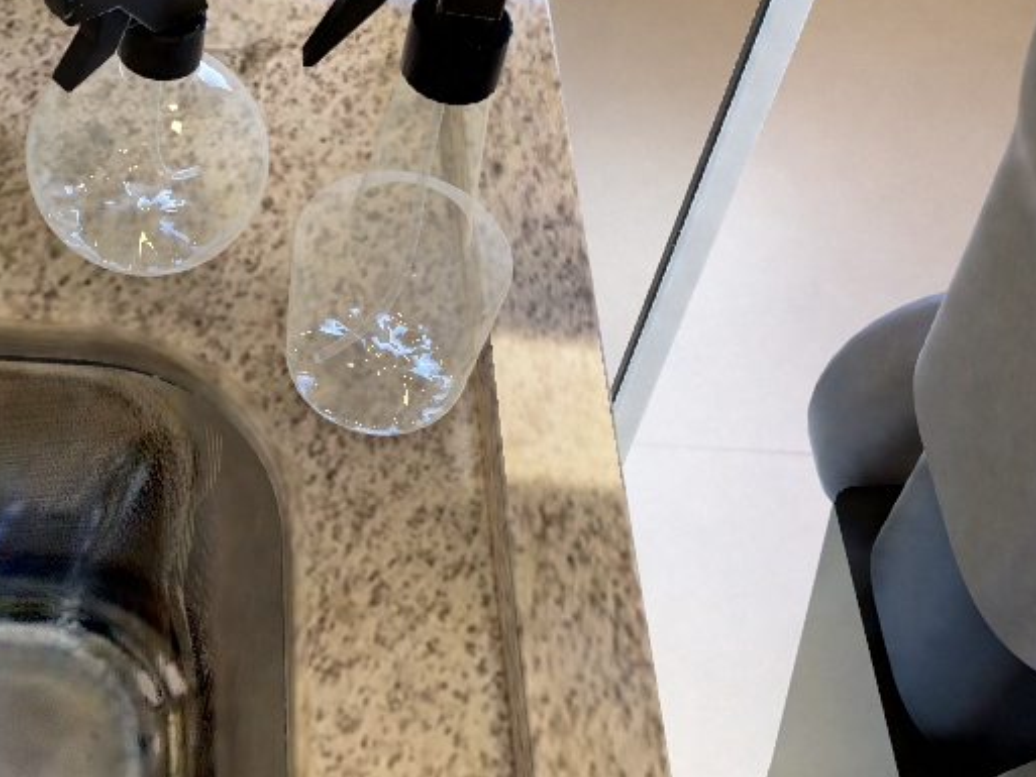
<question>Tell me if the clear spray bottle at (439, 287) would slide into a 200 millimeters opening without touching the sides. Reply YES or NO.</question>
<answer>YES</answer>
<question>How far away does the round clear spray bottle at (110, 154) sit from the point where this was shot? Report lengths in mm.</question>
<answer>around 778 millimeters</answer>
<question>What's the camera's distance to the clear spray bottle at (439, 287)? Report lengths in mm.</question>
<answer>around 752 millimeters</answer>
